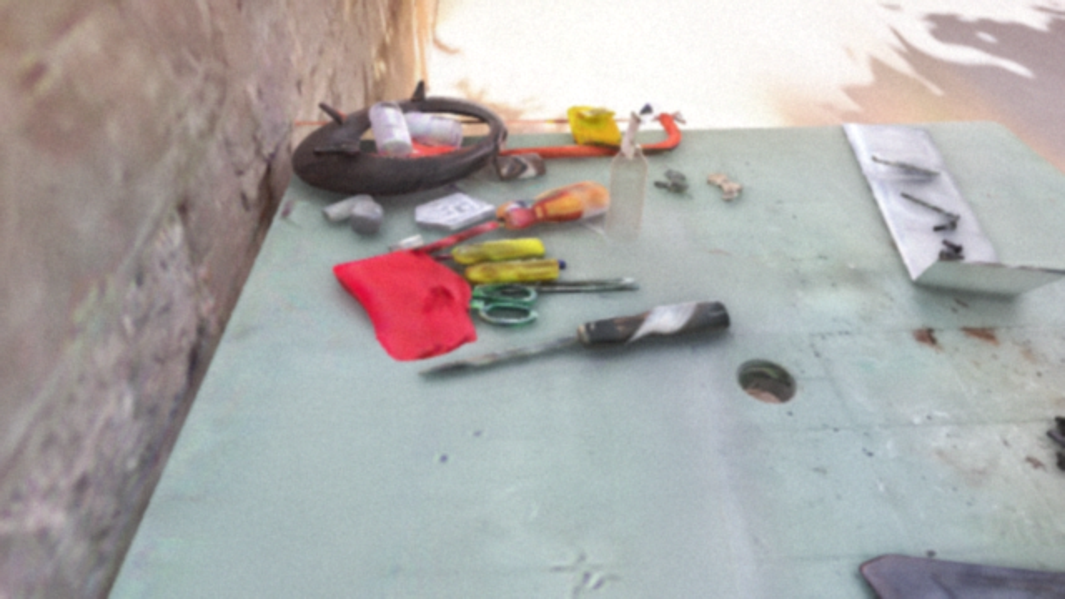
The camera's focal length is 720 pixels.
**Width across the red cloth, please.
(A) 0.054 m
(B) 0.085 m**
B

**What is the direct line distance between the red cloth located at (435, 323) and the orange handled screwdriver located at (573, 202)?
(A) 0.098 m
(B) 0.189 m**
B

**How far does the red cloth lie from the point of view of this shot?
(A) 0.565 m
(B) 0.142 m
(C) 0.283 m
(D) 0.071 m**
A

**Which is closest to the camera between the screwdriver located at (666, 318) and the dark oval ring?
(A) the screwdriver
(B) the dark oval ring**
A

